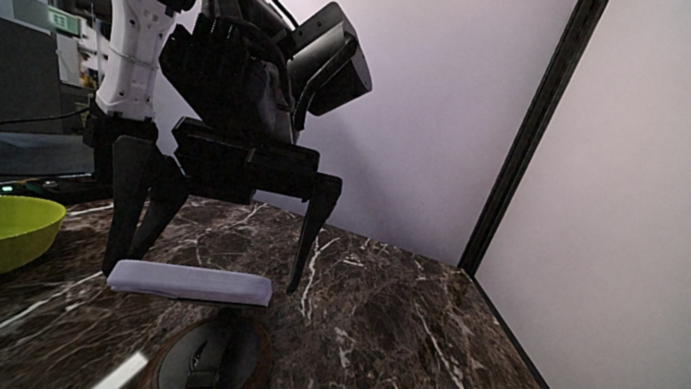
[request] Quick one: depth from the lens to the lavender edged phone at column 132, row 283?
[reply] The depth is 10 cm.
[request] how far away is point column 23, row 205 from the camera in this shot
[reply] Approximately 24 cm.
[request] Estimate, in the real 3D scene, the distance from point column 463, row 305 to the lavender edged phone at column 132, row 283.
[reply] Just about 42 cm.
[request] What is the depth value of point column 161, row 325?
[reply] Around 20 cm.
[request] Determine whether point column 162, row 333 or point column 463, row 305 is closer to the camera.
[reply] Point column 162, row 333, I think.
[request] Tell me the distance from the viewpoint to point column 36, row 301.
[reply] Depth: 19 cm.
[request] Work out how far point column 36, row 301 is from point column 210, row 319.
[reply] Close to 15 cm.
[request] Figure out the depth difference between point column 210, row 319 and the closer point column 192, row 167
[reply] 5 cm behind.
